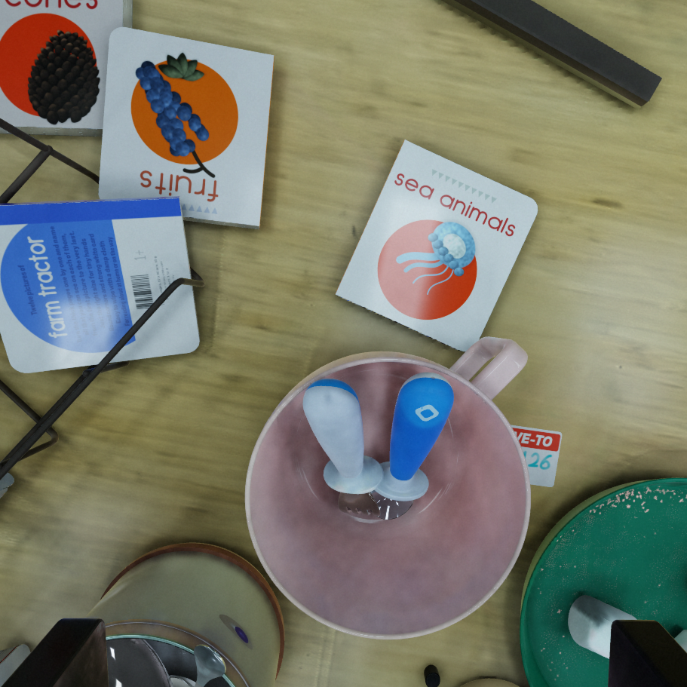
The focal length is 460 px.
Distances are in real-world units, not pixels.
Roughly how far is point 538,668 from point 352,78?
0.386 meters

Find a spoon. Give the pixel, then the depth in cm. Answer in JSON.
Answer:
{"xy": [414, 445], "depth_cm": 21.2}

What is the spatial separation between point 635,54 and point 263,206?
0.806 feet

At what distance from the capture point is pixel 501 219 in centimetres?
27.1

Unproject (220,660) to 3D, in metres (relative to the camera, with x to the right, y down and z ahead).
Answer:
(-0.048, 0.125, 0.184)

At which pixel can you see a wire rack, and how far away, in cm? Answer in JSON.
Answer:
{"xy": [85, 379], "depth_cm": 23.5}

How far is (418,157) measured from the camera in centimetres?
26.8

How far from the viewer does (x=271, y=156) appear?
28.1 centimetres

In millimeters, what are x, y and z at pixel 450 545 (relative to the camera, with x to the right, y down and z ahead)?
(58, 110, 254)

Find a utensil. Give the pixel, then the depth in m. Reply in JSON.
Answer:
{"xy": [346, 446], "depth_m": 0.205}

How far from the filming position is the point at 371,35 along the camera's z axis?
27.7 cm

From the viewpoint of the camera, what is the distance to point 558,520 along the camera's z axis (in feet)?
0.967

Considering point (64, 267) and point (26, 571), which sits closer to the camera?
point (64, 267)

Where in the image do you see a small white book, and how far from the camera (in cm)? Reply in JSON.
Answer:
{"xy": [158, 136], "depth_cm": 25.9}

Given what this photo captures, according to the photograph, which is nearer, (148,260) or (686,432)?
(148,260)

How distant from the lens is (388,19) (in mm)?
276

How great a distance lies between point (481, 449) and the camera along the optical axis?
259 millimetres

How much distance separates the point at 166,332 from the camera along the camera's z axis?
0.269 metres

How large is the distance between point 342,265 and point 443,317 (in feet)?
0.226

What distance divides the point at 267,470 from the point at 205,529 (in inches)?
3.39

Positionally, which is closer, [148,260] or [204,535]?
[148,260]
